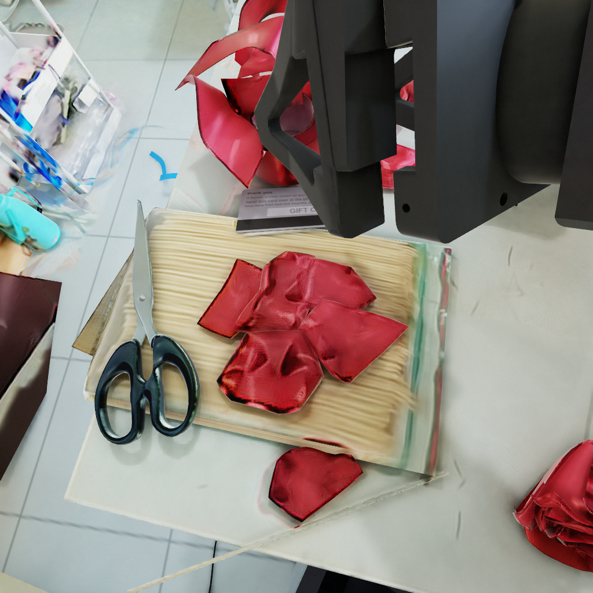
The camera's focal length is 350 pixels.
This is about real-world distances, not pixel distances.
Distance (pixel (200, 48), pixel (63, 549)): 171.5 cm
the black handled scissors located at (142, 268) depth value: 26.5 cm
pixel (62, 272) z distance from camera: 112.4 cm
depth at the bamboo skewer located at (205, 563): 22.0 cm
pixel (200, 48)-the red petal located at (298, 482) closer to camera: The red petal located at (298, 482)
